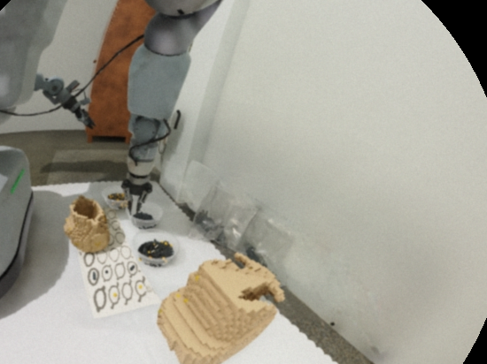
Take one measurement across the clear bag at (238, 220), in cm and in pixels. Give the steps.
True size ≈ 18.4 cm
Edges: (226, 246), (247, 202)
Apparent size = √((247 - 226)² + (246 - 202)²) = 49 px
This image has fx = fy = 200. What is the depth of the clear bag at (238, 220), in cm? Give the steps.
Distance from the camera = focal length × true size / apparent size = 200 × 18.4 / 49 = 75.1 cm
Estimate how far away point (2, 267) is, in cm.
23.9
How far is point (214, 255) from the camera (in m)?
0.695
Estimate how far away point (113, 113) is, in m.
1.516
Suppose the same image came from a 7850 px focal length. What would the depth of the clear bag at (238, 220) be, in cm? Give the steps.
Distance from the camera = focal length × true size / apparent size = 7850 × 18.4 / 49 = 2947.8 cm
